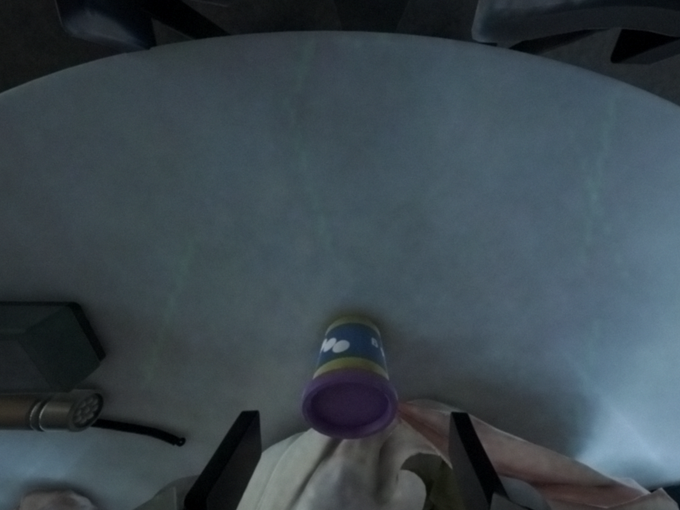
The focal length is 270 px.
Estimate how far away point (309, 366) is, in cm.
19.8
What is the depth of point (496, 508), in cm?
6.6
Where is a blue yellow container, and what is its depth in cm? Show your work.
Position in the image: (364, 341)
Opposite edges: (321, 347), (382, 348)
Size in pixels = √((382 − 321)² + (348 − 347)²) = 61 px
Physical size ≈ 3.7 cm
Distance = focal length × physical size / size in pixels = 270 × 3.7 / 61 = 16.4 cm
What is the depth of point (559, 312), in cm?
18.0
